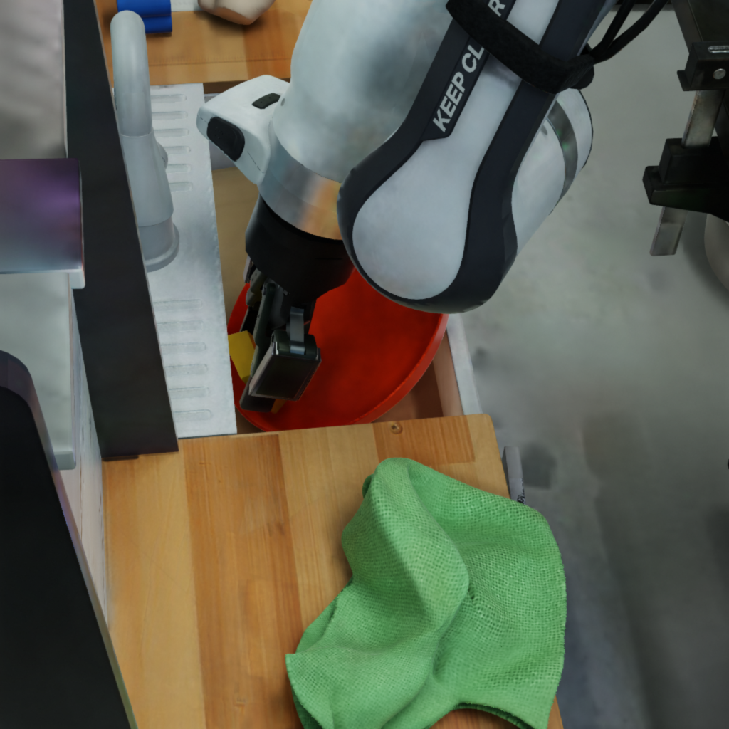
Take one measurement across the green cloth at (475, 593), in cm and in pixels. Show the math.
Actual size: about 13.0 cm
Endpoints: (338, 593), (565, 593)
Apparent size = 565 - 338 = 227 px
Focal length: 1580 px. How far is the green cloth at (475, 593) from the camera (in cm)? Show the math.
Distance from the camera = focal length * actual size / apparent size = 1580 * 13.0 / 227 = 90.5 cm
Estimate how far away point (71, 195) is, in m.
0.46
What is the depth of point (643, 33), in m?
2.14
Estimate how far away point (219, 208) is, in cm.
123.7
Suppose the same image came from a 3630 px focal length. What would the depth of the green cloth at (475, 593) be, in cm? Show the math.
Distance from the camera = focal length * actual size / apparent size = 3630 * 13.0 / 227 = 207.9 cm
